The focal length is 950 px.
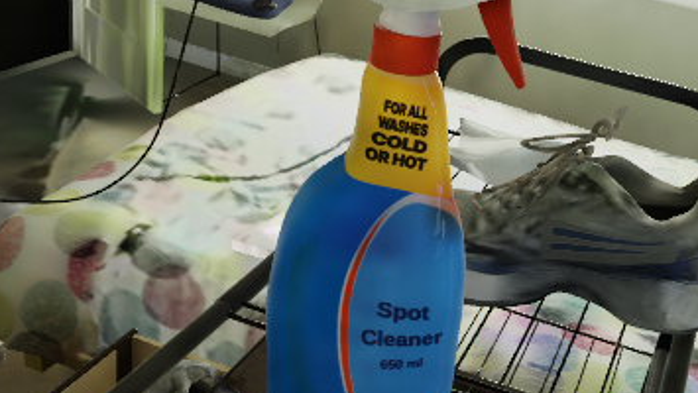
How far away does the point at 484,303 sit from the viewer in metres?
0.648

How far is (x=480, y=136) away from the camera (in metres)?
0.895

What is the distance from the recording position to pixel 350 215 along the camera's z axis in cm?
46.5

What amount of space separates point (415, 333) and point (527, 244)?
0.172m

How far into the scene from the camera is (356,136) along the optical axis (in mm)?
470

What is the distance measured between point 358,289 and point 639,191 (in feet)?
0.939

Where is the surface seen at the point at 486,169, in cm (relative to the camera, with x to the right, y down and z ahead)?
(11.9, -2.3, 82.0)

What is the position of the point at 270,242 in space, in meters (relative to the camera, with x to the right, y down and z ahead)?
(-0.158, 0.094, 1.963)

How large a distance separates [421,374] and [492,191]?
211 mm

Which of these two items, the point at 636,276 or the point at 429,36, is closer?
the point at 429,36

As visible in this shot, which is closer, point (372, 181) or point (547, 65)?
point (372, 181)

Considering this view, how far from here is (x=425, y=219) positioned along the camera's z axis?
0.468m

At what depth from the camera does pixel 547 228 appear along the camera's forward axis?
0.621 metres

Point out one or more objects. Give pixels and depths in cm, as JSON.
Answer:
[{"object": "grey sneaker", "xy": [681, 244], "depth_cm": 61.0}]

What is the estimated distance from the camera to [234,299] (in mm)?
622

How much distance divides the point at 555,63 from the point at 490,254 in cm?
30.4

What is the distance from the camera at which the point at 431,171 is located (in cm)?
46.8

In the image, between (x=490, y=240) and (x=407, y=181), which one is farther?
(x=490, y=240)
